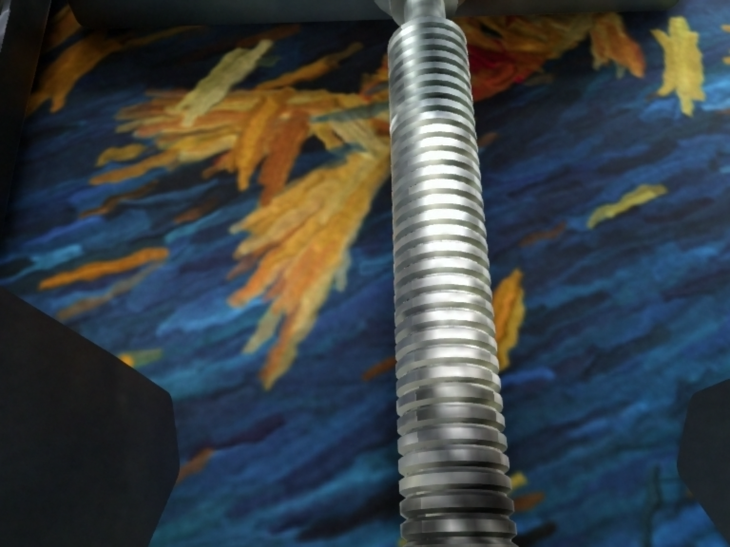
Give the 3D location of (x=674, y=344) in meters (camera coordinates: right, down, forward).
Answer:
(0.059, 0.014, 0.120)

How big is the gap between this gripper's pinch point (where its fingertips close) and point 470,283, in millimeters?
29

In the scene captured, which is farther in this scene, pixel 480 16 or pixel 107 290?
pixel 480 16

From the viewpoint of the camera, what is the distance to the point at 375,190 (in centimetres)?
13.5

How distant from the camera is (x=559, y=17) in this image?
15.9cm

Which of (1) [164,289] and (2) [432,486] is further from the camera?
(1) [164,289]

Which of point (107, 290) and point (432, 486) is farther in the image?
point (107, 290)

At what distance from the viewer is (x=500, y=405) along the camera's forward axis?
9.5cm

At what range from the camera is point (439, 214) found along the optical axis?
105 mm

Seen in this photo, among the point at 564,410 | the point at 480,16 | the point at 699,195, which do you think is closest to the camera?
the point at 564,410

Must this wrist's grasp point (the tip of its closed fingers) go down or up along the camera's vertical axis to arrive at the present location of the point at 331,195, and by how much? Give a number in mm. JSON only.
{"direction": "up", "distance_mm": 36}

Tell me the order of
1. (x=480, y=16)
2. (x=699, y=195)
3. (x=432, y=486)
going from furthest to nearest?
(x=480, y=16), (x=699, y=195), (x=432, y=486)

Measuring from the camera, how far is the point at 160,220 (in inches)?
5.12

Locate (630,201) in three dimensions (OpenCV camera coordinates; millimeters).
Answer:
(57, -15, 135)

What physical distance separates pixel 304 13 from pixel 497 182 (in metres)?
0.063

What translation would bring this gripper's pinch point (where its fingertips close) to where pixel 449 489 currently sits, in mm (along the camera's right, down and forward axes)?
(3, 10, 7)

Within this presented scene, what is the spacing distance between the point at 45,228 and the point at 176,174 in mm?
28

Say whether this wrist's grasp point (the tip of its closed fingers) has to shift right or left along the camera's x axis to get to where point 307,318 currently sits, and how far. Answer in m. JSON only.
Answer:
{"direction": "left", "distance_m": 0.019}

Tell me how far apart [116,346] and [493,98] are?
9.8 centimetres

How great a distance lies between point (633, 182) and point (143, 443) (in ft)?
0.373

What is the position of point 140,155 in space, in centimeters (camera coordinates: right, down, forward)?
(-4.9, -2.6, 13.7)

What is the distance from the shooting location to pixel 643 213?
5.26 inches

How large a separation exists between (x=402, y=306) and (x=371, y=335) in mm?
19

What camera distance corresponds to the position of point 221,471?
0.108 metres

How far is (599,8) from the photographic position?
0.516 ft

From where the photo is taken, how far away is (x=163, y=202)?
13.2 cm

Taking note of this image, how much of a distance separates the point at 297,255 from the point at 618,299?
2.53 inches
